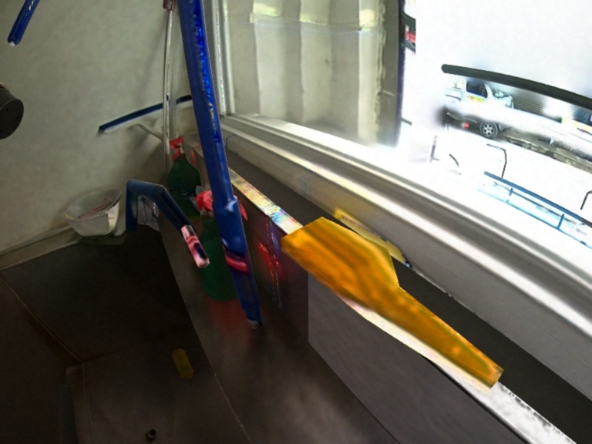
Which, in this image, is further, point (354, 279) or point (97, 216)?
point (97, 216)

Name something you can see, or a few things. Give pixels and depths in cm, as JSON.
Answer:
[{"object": "yellow rounded cylinder", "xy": [181, 368], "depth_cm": 64.7}, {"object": "blue pipe", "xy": [242, 278], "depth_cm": 29.9}, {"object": "whitish plastic tub", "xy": [102, 212], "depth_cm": 51.3}, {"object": "orange-yellow utensil", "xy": [370, 262], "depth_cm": 22.0}]

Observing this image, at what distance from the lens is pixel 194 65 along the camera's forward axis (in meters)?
0.19

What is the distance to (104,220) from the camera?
535 millimetres

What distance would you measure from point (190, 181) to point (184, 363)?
462 millimetres

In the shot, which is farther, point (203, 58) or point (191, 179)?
point (191, 179)

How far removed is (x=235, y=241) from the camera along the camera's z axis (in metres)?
0.27

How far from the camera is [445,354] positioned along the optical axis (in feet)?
0.47

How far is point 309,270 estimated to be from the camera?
0.23 metres

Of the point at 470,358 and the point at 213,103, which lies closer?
the point at 470,358

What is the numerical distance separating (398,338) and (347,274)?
0.199 ft

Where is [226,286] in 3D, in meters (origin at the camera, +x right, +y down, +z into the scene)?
(-0.093, 0.086, 0.380)

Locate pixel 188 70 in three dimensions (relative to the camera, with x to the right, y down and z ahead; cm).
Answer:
(-8.1, -11.4, 19.2)

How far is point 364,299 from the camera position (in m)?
0.19

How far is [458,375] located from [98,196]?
75.9 centimetres

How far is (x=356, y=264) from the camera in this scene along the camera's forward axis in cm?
21.8

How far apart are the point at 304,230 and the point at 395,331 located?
4.87 inches

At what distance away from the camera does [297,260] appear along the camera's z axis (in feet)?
0.79
